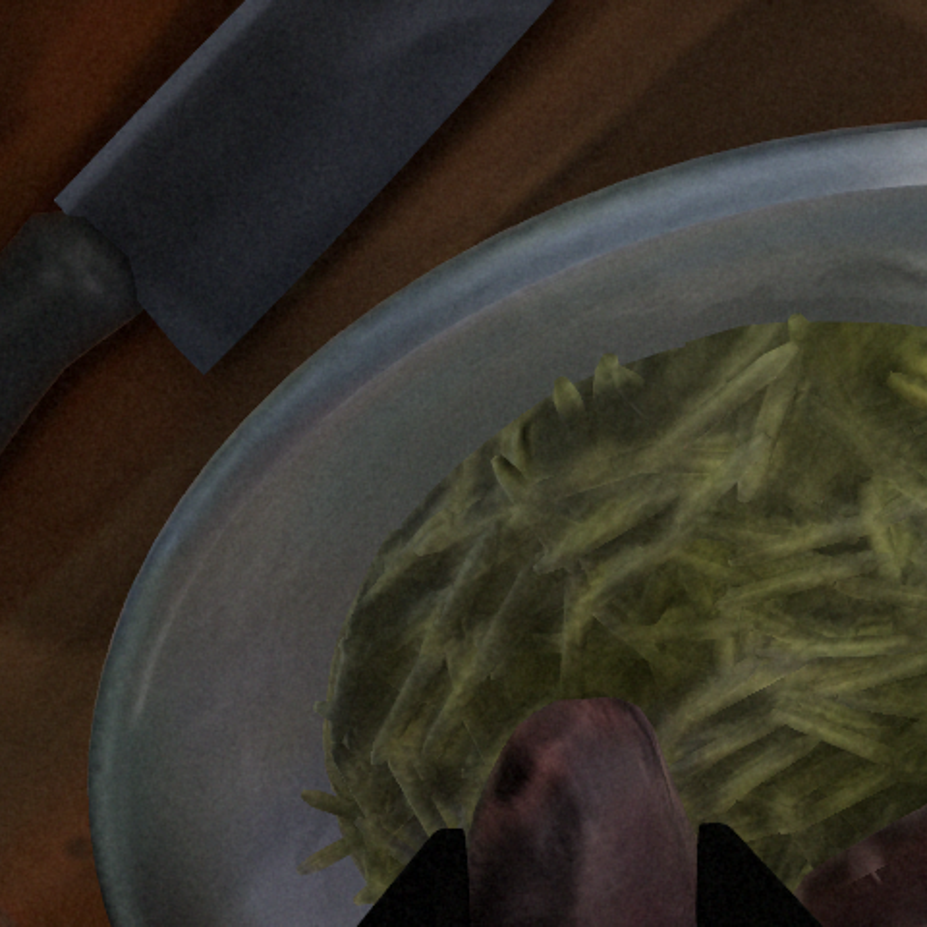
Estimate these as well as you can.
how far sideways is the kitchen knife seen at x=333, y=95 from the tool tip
29 millimeters to the left
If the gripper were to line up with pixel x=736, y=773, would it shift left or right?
right
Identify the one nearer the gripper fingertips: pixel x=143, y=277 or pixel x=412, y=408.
pixel x=412, y=408
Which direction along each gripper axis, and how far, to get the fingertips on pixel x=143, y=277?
55 millimeters to the left; 56 millimeters up; 41 millimeters forward
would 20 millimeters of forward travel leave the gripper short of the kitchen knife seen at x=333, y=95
yes
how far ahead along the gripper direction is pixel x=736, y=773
17 millimeters
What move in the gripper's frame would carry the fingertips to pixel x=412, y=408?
18 millimeters to the left; 49 millimeters up; 11 millimeters forward
